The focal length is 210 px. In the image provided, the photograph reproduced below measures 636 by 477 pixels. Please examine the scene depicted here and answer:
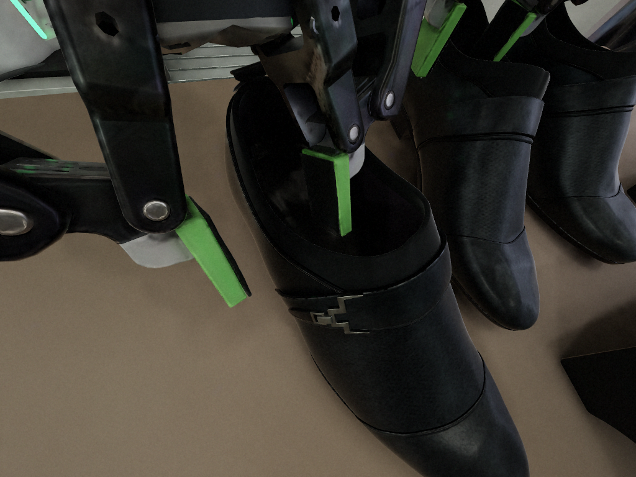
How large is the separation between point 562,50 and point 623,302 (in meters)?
0.25

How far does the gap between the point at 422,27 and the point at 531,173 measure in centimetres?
19.2

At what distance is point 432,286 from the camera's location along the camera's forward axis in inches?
3.41

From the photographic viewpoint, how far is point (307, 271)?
0.09 meters

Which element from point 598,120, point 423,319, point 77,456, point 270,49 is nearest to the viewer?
point 270,49

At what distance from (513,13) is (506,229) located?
0.458 ft

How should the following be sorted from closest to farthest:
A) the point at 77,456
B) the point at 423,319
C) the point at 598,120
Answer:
the point at 423,319, the point at 77,456, the point at 598,120

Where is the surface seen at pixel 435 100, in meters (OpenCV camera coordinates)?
(0.094, -0.110, 0.167)

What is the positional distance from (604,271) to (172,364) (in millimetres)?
414

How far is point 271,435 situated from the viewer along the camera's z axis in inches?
5.30

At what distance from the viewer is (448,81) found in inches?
6.11

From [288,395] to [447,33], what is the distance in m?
0.25

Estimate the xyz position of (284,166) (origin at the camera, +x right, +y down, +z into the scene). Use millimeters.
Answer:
(-25, -52, 152)

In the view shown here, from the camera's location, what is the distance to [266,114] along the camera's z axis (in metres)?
0.13

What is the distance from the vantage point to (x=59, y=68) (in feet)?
1.03

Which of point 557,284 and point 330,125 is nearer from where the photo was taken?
point 330,125

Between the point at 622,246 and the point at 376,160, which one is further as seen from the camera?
the point at 622,246

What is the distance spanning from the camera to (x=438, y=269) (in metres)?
0.09

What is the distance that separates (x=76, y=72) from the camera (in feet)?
0.10

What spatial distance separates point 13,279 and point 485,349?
1.160 ft

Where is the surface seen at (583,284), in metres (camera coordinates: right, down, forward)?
(0.271, 0.047, 0.212)

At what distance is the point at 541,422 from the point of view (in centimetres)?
16.3

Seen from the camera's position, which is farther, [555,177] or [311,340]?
[555,177]
